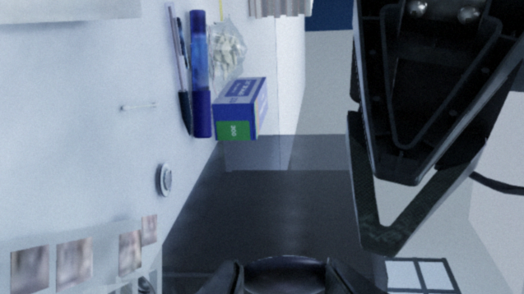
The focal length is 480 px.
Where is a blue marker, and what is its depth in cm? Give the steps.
Pixel: (199, 66)
Opposite edges: (197, 9), (200, 90)
Size in pixels = √((200 - 197)² + (90 - 9)²) = 81 px
Physical size ≈ 8.5 cm
Distance = focal length × physical size / size in pixels = 480 × 8.5 / 81 = 50.4 cm
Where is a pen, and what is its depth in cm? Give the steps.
Pixel: (178, 65)
Opposite edges: (168, 1), (189, 135)
Size in pixels = √((189 - 168)² + (135 - 1)²) = 136 px
Physical size ≈ 13.6 cm
Distance = focal length × physical size / size in pixels = 480 × 13.6 / 136 = 48.0 cm
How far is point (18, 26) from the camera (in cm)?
23.7
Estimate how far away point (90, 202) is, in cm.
31.0
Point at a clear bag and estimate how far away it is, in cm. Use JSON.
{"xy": [220, 66], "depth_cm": 61.6}
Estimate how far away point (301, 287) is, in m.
0.157
